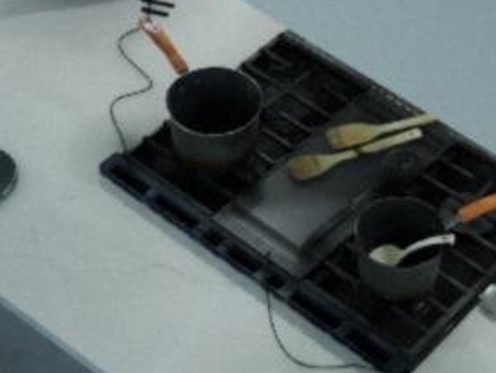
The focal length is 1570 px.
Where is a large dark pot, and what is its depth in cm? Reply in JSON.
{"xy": [216, 140], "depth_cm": 307.1}
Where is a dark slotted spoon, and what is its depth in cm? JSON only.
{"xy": [333, 221], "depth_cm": 305.0}
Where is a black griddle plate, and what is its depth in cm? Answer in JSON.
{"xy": [294, 203], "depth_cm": 311.0}
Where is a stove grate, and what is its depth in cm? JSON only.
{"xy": [444, 310], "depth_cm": 292.6}
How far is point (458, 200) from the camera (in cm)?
312.5
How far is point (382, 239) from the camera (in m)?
3.031
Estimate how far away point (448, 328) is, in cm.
292.5
